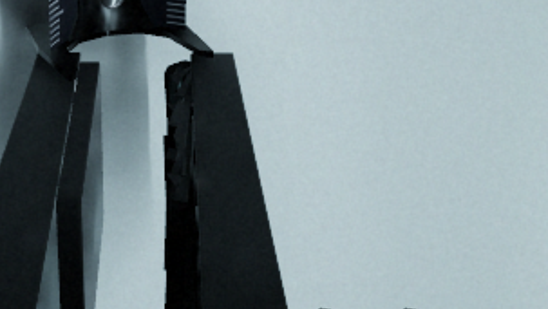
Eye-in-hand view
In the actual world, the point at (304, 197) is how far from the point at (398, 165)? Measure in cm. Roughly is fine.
around 2 cm
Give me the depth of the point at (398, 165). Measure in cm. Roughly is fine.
around 24 cm
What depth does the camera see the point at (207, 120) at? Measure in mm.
around 168 mm
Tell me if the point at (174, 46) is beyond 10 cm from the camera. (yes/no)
yes
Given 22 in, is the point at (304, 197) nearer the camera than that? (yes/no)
yes
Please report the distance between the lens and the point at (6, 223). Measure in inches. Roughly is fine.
around 6 in
